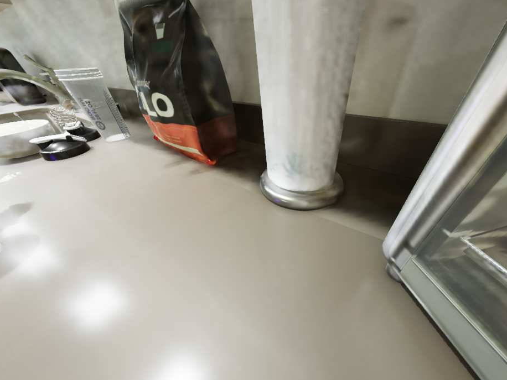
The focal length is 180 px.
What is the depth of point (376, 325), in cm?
17.0
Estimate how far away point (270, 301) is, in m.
0.189
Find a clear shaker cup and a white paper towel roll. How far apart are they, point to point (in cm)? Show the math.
Clear shaker cup: at (109, 126), depth ≈ 53.8 cm
White paper towel roll: at (295, 91), depth ≈ 20.7 cm
Gap in the image plane ≈ 53.8 cm
Depth gap = 53.8 − 20.7 = 33.1 cm
Total distance = √(gap in the image plane² + depth gap²) = √(53.8² + 33.1²) = 63.2 cm
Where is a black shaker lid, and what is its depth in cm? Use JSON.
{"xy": [63, 145], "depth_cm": 47.2}
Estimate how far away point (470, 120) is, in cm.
10.7
